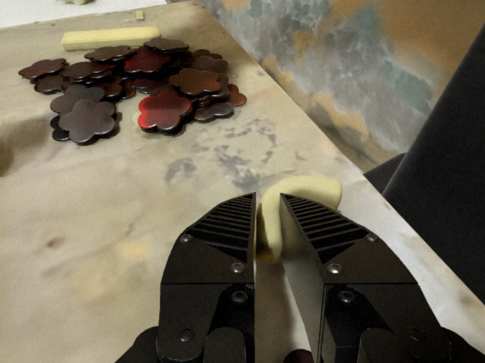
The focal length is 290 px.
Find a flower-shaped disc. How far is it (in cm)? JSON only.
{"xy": [217, 106], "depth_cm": 23.1}
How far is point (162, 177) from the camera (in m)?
0.190
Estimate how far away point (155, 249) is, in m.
0.158
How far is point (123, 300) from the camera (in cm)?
14.1
